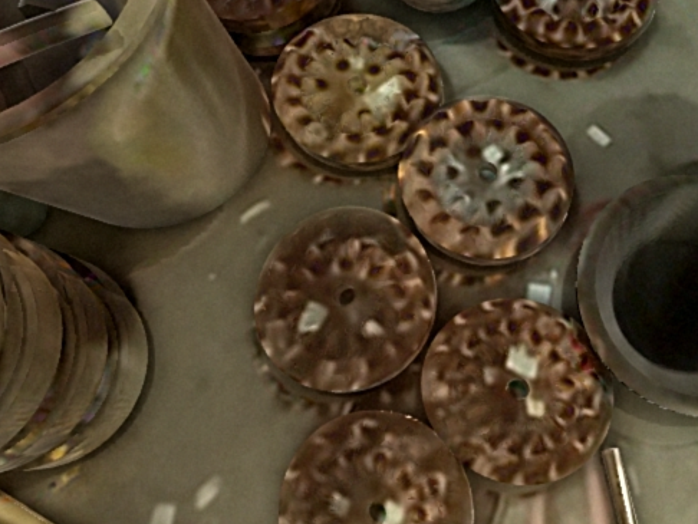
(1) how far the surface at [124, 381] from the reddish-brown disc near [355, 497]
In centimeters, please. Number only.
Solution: 16.9
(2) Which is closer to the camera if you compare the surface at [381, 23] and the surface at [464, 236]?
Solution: surface at [464, 236]
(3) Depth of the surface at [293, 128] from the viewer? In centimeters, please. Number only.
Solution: 41.3
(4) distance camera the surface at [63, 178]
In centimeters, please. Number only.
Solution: 34.5
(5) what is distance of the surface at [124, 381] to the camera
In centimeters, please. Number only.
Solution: 38.1
